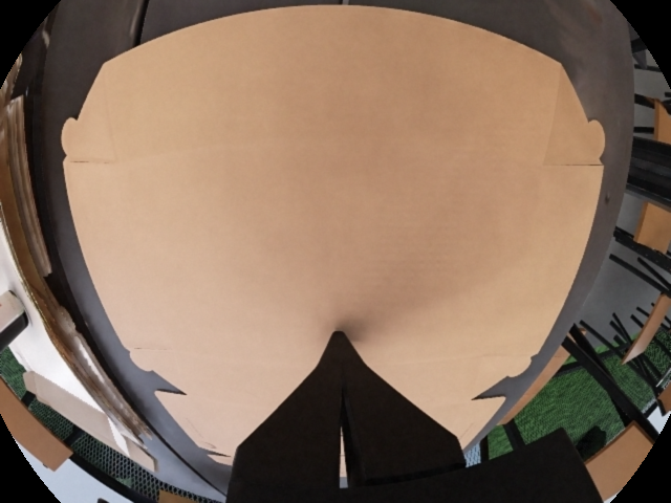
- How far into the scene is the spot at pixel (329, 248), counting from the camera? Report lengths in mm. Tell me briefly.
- It's 92 millimetres away.
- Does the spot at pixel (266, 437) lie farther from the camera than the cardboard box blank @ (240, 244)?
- No.
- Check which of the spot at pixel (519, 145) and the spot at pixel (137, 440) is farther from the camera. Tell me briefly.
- The spot at pixel (137, 440) lies farther out.
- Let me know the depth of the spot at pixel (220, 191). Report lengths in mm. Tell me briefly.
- 83 millimetres or so.
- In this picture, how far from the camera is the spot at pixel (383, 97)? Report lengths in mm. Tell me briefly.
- Around 70 millimetres.
